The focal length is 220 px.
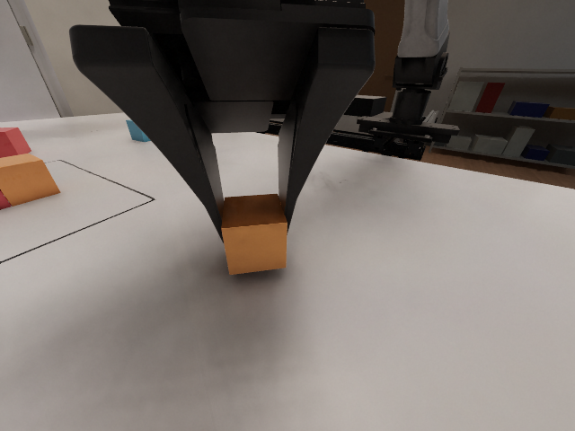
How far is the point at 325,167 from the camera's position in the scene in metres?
0.369

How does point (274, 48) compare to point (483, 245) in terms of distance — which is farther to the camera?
point (483, 245)

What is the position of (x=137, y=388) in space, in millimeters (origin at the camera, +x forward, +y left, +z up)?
(100, 69, -79)

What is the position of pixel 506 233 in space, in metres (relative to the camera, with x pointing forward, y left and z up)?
(0.220, -0.220, -0.018)

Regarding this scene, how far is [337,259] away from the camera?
178 mm

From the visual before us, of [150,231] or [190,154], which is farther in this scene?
[150,231]

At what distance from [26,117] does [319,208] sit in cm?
90.0

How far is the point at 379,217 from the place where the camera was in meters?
0.236

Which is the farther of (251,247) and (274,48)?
(251,247)

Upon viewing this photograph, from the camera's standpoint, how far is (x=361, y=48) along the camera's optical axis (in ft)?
0.228

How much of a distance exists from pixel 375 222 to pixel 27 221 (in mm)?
339

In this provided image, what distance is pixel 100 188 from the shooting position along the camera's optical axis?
272 mm

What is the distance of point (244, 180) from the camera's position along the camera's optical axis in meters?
0.310

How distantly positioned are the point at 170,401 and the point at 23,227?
0.225 m

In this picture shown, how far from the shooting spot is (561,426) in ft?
0.310

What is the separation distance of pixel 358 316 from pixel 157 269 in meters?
0.144

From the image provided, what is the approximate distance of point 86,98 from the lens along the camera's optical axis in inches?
47.40
